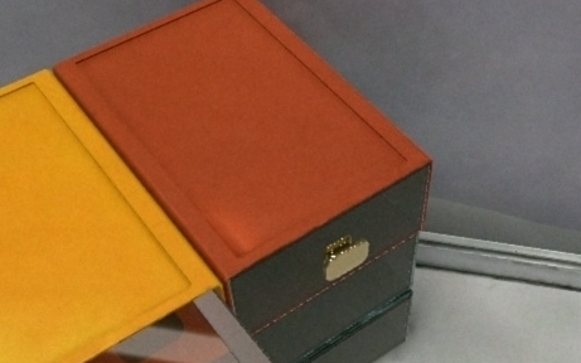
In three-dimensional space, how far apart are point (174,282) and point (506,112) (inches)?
~14.7 in.
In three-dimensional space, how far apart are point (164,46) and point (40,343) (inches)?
~10.2 in.
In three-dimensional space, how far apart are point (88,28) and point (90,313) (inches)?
~14.3 in.
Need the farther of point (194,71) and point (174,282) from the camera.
Point (194,71).
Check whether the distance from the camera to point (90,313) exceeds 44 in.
Nope.
